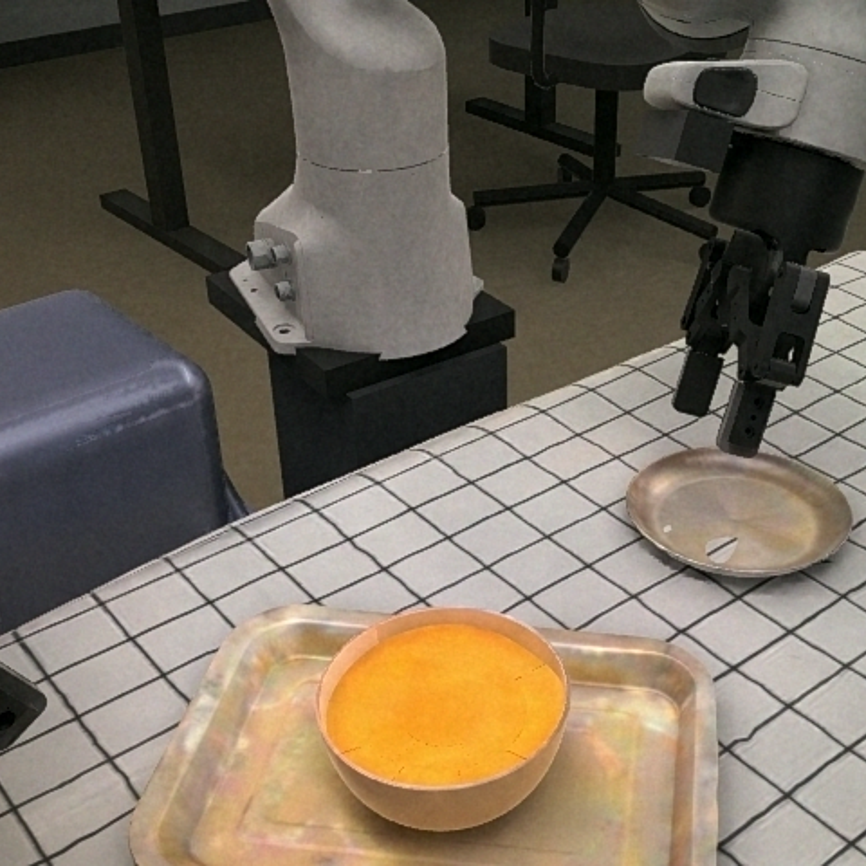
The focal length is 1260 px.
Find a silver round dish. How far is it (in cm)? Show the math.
Pixel: (699, 491)
Edges: (626, 502), (853, 522)
Apparent span = √((853 − 626)² + (522 − 502)²) = 228 px
True span ≈ 13.9 cm
Depth = focal length × true span / apparent span = 1260 × 13.9 / 228 = 76.8 cm
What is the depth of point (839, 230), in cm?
66.8
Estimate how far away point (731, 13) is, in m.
0.680
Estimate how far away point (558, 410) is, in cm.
90.4
